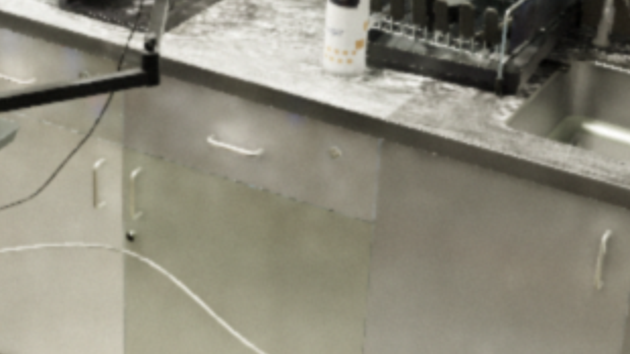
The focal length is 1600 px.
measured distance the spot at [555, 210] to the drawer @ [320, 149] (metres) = 0.4
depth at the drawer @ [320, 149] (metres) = 2.8
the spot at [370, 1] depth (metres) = 2.8
